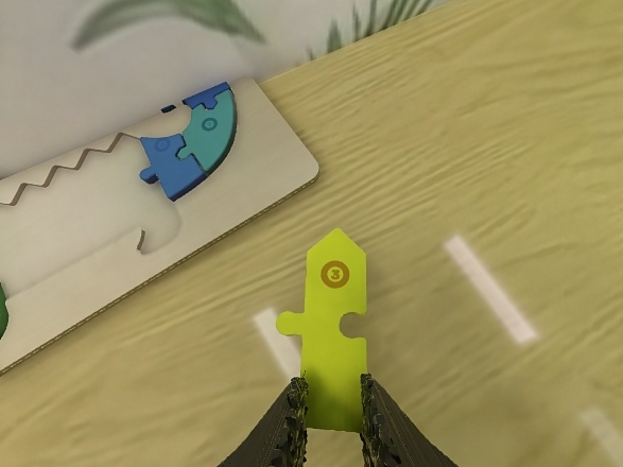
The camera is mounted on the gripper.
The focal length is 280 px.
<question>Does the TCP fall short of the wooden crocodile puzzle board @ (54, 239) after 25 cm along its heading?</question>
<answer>No</answer>
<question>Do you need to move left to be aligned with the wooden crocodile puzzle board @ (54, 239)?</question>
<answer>Yes</answer>
